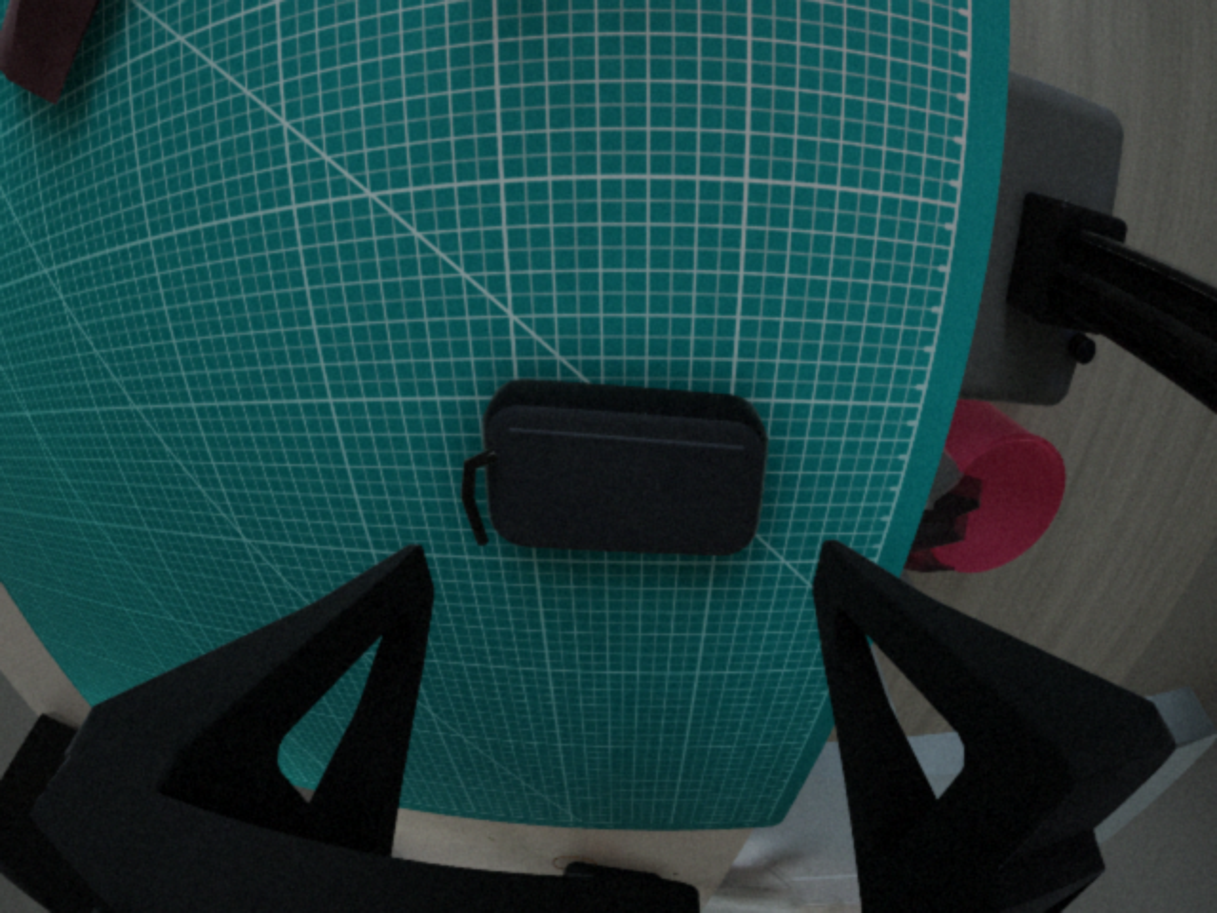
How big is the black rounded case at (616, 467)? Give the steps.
Physical span ~ 6.7 cm
Edges: (466, 460), (765, 475)
Span in the image = sqrt((765 - 466)**2 + (475 - 460)**2) = 299 px
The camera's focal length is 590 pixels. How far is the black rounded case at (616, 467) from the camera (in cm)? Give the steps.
Distance = focal length * physical span / span in the image = 590 * 6.7 / 299 = 13.2 cm
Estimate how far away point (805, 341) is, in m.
0.127
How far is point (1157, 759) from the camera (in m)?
0.039
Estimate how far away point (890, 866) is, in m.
0.071
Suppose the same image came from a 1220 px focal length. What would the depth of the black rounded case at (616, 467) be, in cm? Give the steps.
Distance = focal length * physical span / span in the image = 1220 * 6.7 / 299 = 27.3 cm
